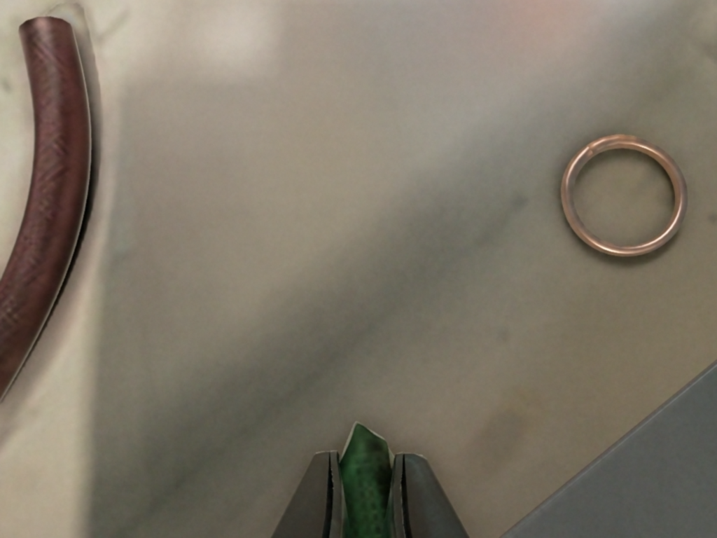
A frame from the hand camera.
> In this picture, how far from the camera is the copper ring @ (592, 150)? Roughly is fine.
Maybe 11 cm.
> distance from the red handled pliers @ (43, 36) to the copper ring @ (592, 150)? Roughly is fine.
roughly 10 cm
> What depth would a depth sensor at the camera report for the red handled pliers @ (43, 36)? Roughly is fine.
Depth: 11 cm.
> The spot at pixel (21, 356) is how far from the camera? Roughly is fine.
I'd say 11 cm.
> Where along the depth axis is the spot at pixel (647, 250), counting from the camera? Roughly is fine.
It's 11 cm away.
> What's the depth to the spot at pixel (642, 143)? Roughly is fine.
Close to 11 cm.
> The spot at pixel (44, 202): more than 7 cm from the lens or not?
yep
